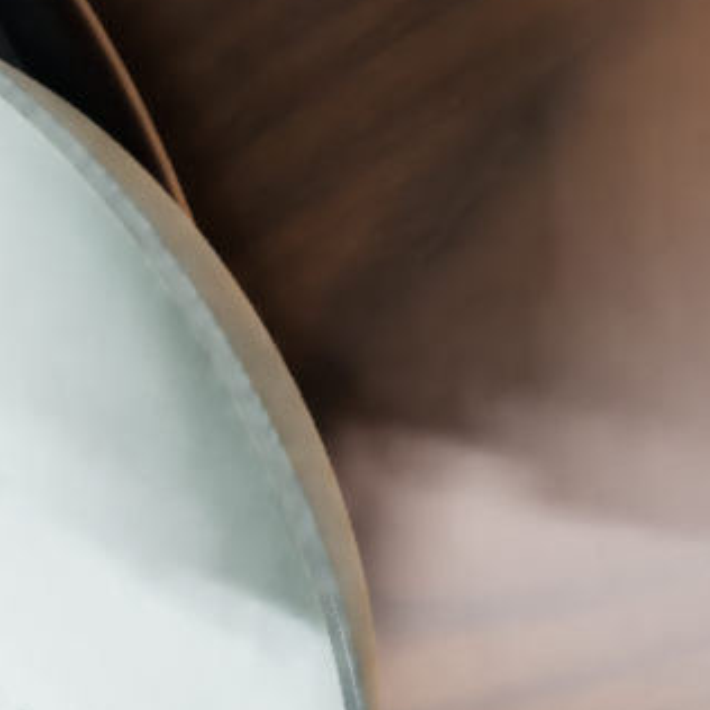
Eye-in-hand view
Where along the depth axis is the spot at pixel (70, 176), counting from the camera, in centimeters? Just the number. 10.2
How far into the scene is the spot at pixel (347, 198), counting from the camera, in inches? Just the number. 4.8
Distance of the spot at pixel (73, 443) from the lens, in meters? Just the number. 0.114
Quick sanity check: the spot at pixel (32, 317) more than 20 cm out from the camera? no
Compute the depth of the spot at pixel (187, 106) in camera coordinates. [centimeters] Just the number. 12.4
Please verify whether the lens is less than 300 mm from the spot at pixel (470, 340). yes
